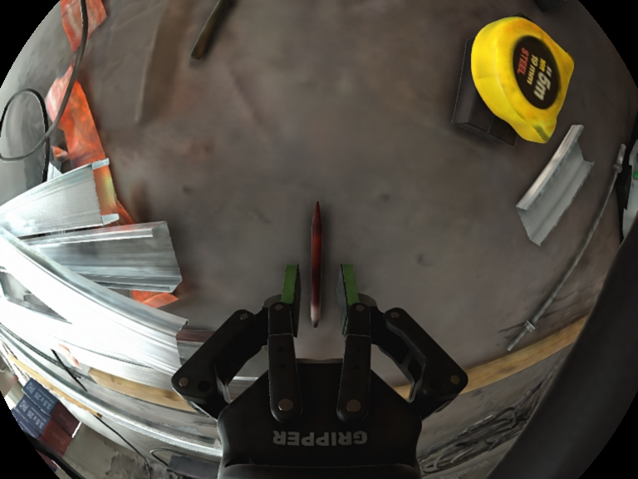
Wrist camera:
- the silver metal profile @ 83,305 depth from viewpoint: 119 mm.
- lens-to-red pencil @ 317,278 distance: 175 mm.
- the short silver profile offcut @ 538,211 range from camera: 163 mm.
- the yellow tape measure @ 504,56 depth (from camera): 72 mm.
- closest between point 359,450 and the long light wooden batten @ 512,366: Point 359,450.
